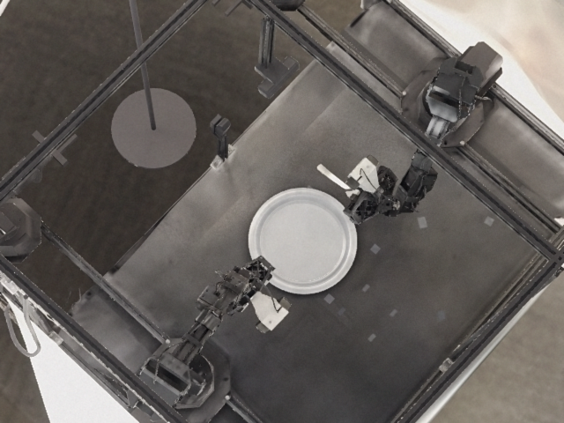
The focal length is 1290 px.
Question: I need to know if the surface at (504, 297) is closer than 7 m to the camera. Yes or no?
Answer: yes

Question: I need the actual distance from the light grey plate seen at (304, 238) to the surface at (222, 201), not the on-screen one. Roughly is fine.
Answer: 0.2 m

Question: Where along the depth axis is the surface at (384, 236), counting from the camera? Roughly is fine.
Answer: 3.2 m

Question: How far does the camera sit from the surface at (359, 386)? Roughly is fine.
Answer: 3.1 m

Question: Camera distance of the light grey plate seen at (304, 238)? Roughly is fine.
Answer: 3.1 m

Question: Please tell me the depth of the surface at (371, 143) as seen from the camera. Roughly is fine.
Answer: 3.2 m

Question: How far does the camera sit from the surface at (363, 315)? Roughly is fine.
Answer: 3.1 m

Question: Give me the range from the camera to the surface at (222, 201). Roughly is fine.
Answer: 3.2 m

